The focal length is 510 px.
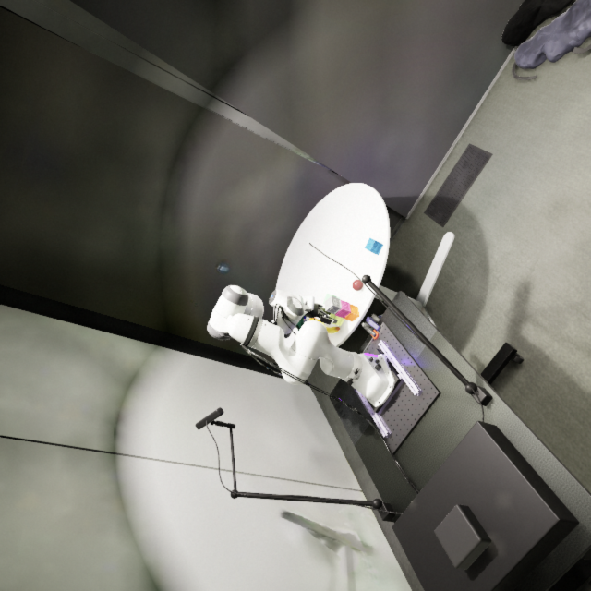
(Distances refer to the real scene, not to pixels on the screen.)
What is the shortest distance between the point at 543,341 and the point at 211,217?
1.931m

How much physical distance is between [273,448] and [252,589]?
0.932 meters

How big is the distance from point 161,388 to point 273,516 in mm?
952

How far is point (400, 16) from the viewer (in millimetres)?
2808

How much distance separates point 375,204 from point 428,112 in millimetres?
988

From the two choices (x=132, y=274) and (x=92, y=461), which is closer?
(x=92, y=461)

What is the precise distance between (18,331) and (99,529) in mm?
1251

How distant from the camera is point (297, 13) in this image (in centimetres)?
264.2

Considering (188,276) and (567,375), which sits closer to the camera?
(567,375)

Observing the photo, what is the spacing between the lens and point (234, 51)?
263.5 centimetres

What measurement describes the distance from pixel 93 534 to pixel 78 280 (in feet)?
5.225

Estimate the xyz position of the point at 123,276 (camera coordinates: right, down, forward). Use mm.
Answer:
(-1054, -116, 3133)

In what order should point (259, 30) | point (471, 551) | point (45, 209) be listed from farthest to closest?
point (45, 209) > point (259, 30) > point (471, 551)

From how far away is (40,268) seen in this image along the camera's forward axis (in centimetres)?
295.9

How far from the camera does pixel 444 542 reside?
4.758ft

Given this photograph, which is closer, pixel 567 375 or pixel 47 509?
pixel 47 509

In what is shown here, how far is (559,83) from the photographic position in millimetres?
2764

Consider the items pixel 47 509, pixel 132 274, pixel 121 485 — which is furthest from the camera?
pixel 132 274

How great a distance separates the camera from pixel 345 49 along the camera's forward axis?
2.803 meters

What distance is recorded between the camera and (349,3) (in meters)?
2.696

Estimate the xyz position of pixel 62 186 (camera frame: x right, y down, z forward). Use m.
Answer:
(-1.256, -0.590, 2.759)

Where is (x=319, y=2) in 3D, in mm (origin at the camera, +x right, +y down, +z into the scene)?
(127, -1517, 2649)

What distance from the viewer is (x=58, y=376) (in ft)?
8.439
